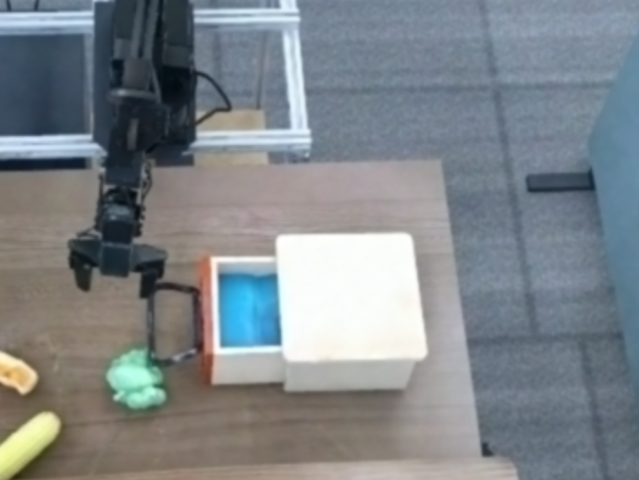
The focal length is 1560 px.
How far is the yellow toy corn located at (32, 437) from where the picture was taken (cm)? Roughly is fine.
The camera is separated from the yellow toy corn located at (32, 437) by 166 cm.
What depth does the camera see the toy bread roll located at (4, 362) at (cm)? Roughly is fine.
From where the picture was taken, the toy bread roll located at (4, 362) is about 171 cm away.
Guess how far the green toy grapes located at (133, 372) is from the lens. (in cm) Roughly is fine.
The green toy grapes located at (133, 372) is at a depth of 170 cm.
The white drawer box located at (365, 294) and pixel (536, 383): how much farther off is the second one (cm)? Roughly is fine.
The range offset of pixel (536, 383) beyond the white drawer box located at (365, 294) is 87 cm.
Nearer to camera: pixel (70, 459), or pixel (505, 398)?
Between pixel (70, 459) and pixel (505, 398), the one more in the foreground is pixel (70, 459).
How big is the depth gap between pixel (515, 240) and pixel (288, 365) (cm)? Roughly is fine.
Compared with pixel (288, 365), pixel (515, 240) is farther from the lens by 100 cm.
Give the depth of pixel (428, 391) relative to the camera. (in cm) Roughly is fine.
Relative to the camera, pixel (428, 391) sits at a depth of 176 cm.
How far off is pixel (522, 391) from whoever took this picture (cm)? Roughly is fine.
From the lens, pixel (522, 391) is about 256 cm away.
